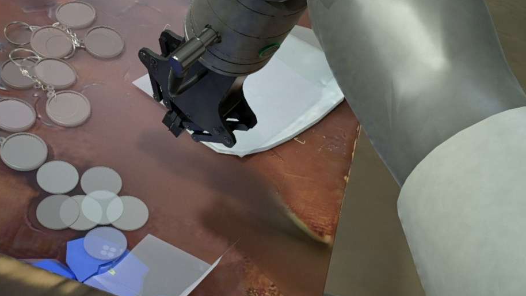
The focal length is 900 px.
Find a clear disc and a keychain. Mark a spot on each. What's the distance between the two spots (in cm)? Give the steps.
Clear disc: pixel (102, 202), depth ≈ 78.5 cm
Keychain: pixel (46, 69), depth ≈ 87.3 cm
Offset in the image plane ≈ 14.0 cm
Depth offset = 87.3 - 78.5 = 8.8 cm
Distance = √(offset in the image plane² + depth offset²) = √(14.0² + 8.8²) = 16.5 cm
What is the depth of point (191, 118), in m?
0.611
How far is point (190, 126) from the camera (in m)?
0.627
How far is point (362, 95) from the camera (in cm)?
34.8
